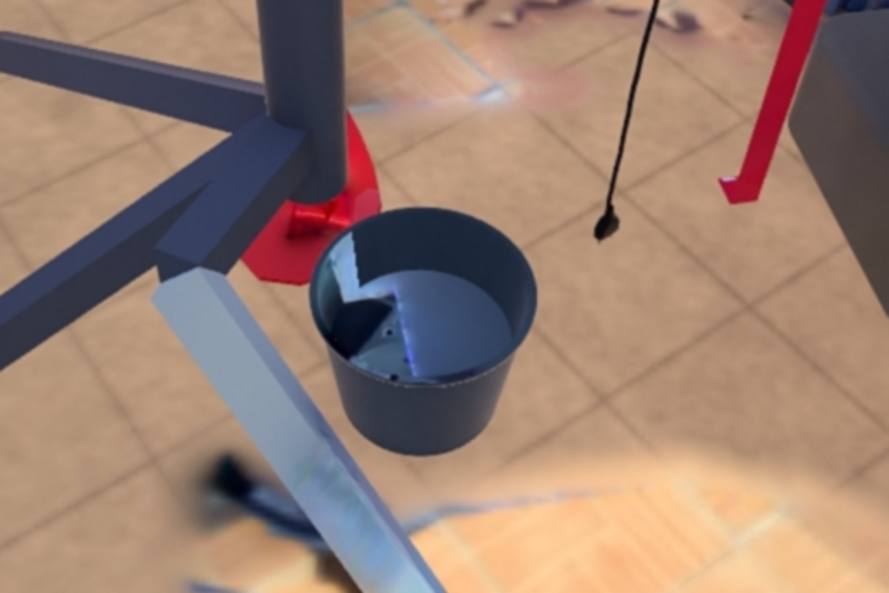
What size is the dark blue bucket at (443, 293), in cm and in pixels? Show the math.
Actual span ≈ 33.7 cm
Edges: (363, 435), (458, 212)
Span in the image = √((458 - 363)² + (435 - 212)²) = 242 px
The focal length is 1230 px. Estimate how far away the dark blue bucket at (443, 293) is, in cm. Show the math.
Depth = focal length × actual span / span in the image = 1230 × 33.7 / 242 = 171.3 cm
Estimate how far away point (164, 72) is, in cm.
175.7
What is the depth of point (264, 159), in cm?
145.6
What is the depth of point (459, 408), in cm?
161.6
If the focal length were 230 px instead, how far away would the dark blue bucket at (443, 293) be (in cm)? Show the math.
Depth = focal length × actual span / span in the image = 230 × 33.7 / 242 = 32.0 cm
